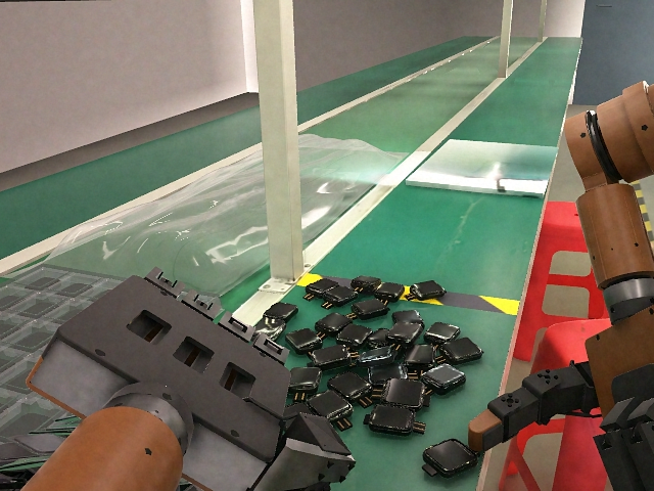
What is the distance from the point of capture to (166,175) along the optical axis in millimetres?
1416

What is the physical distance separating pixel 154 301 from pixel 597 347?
38.2 centimetres

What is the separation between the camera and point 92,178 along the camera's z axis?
4.605 ft

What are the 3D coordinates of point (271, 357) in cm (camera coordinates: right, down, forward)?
(-3.8, 7.7, 42.6)

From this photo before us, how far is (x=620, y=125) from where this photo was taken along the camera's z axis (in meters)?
0.521

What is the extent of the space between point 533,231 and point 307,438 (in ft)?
2.614

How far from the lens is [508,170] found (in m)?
1.353

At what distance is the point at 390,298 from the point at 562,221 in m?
1.299

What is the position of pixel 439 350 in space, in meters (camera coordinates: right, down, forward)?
(0.126, 0.117, 0.684)

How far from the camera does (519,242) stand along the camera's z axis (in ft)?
3.254

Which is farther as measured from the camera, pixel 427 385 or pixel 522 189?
pixel 522 189

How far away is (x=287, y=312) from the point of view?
0.768 metres

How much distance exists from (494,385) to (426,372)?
0.233 ft

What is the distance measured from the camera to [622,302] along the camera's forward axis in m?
0.500

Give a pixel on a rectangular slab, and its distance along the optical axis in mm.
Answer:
(496, 160), 1438 mm

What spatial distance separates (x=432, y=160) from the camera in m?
1.449

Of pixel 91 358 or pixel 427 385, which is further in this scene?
pixel 427 385
